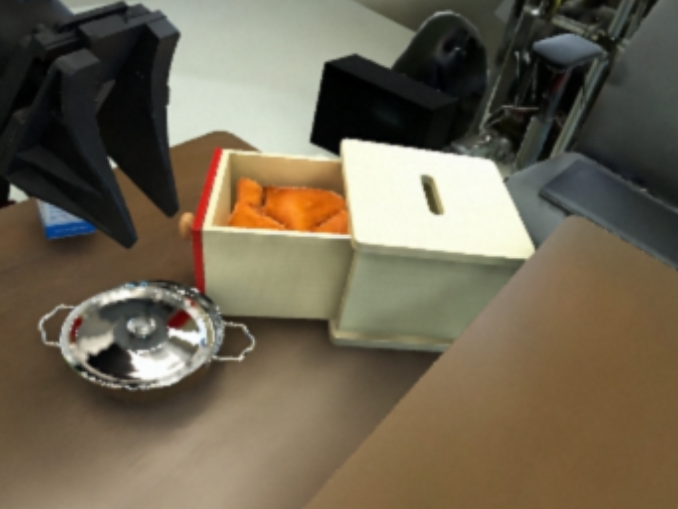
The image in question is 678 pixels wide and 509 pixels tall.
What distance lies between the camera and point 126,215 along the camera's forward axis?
0.390 metres

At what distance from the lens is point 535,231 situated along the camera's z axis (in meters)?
1.199

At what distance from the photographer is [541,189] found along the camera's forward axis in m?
1.241

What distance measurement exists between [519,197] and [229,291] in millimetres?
883

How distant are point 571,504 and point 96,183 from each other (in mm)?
313

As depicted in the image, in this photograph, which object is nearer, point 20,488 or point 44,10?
point 44,10

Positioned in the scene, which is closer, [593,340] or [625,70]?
[593,340]

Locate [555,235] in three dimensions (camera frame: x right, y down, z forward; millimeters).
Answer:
(174, -15, 486)

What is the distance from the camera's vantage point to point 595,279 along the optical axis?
17.85 inches

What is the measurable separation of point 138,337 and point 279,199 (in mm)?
165

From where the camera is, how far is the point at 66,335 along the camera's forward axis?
1.459 feet

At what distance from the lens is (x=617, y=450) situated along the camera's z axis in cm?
33.8

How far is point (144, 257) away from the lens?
56.6cm

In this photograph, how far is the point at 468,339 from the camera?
0.380 metres

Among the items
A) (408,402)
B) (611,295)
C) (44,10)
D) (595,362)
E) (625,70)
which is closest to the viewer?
(408,402)

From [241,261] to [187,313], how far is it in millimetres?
54

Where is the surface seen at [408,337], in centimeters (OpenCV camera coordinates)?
(6.1, 7.0, 53.6)
